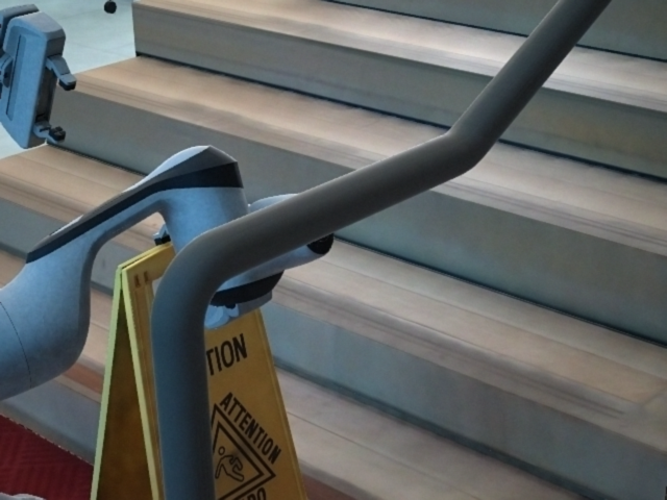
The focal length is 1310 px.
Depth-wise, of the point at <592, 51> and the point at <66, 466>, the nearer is the point at <66, 466>.
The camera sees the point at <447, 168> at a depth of 1.2 m.
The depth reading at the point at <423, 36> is 3.0 m.
